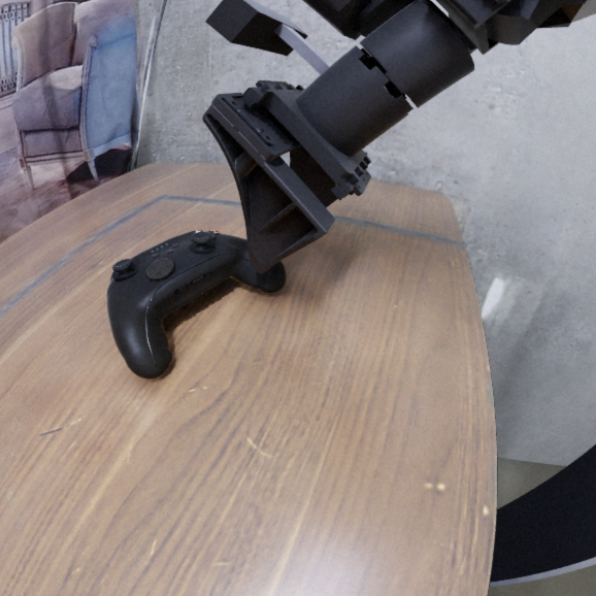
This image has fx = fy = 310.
Could you check which is nearer to the camera, the point at <491, 334> or the point at <253, 258>?
=> the point at <253, 258>
For this image, determine the depth of the black controller seen at <147, 288>. A rough figure will do.
=> about 20 centimetres
Where along the depth axis is the point at <39, 209>, counting from the camera? A rough figure will do.
=> about 46 centimetres
What depth does the camera see the point at <438, 571> at? A rough figure will do.
=> about 10 centimetres
the point at <87, 427> further than 6.7 centimetres from cam
Reply YES or NO.
=> YES
